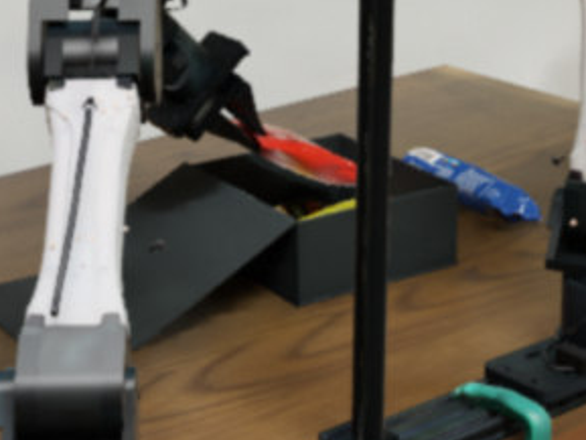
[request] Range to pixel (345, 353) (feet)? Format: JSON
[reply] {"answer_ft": 4.9}
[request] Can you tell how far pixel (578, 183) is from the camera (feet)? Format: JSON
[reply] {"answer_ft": 4.6}
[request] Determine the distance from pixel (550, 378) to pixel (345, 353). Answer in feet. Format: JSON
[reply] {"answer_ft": 0.6}
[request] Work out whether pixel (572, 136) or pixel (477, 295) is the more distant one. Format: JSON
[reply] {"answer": "pixel (572, 136)"}
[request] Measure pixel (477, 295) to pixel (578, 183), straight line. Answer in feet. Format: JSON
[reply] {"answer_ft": 0.8}
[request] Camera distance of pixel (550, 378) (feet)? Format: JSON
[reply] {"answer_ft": 4.5}
